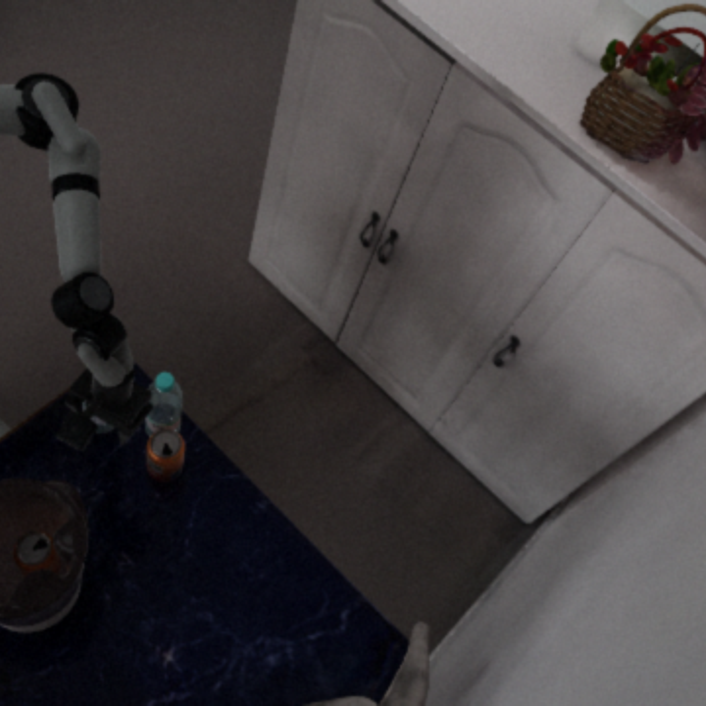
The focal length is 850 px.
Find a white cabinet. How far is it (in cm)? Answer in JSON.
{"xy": [534, 434], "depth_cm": 220.9}
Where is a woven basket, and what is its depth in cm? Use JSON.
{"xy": [644, 114], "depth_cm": 148.6}
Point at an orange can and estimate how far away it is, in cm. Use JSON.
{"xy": [163, 467], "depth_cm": 149.4}
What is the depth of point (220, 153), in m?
2.952
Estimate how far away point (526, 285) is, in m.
1.894
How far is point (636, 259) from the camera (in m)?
1.637
